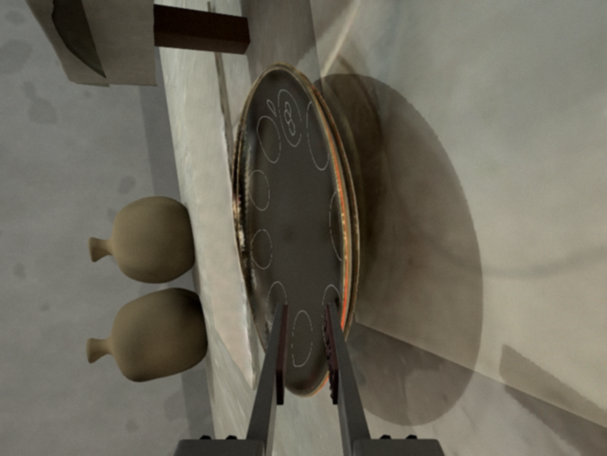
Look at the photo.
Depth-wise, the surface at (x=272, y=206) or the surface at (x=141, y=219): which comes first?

The surface at (x=272, y=206) is the nearer one.

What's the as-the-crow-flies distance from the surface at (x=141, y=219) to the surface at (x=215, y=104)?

1072 mm or so.

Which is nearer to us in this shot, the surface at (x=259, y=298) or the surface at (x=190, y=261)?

Pretty sure it's the surface at (x=259, y=298).

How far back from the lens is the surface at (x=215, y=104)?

709 mm from the camera.

